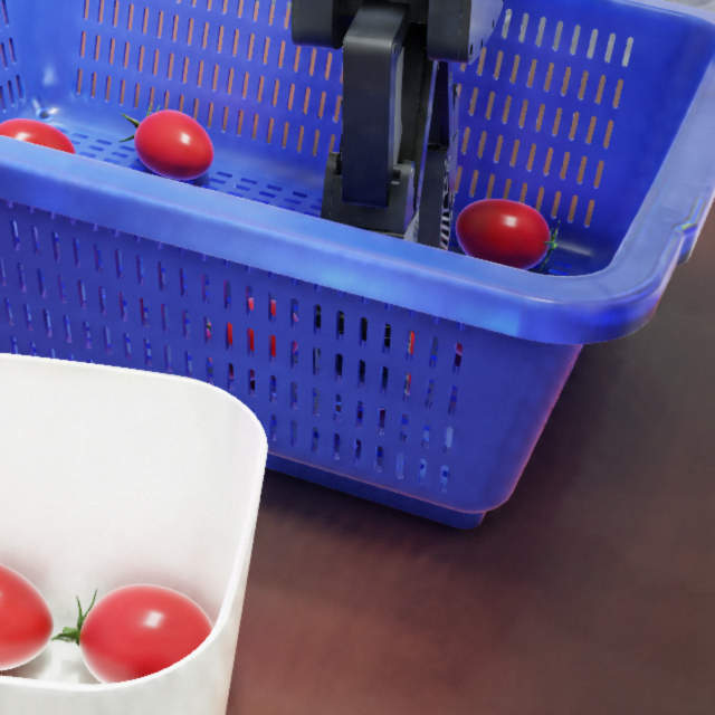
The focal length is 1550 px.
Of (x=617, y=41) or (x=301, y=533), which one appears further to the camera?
(x=617, y=41)

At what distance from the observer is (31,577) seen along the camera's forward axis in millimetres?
438

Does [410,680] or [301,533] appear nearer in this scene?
[410,680]

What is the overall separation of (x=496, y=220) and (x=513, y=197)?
0.149 ft

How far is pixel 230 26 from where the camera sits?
67.9 centimetres

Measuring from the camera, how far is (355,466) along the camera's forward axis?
1.644 ft

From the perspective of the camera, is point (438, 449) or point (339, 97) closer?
point (438, 449)

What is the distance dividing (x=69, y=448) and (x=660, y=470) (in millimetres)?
230

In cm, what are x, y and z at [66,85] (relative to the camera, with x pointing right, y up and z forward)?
(-13.4, 12.6, 71.5)

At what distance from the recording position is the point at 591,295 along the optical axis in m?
0.416

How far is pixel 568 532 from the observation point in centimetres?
51.7

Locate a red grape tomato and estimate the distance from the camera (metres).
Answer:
(503, 221), 0.620 metres

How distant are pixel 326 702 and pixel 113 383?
113 mm

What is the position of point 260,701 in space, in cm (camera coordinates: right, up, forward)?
(-2.7, -9.7, 43.9)

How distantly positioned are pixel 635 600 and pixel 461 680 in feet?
0.233

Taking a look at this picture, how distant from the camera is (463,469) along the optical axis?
1.586ft

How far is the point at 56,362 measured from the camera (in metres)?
0.403

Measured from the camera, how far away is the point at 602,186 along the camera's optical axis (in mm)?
649
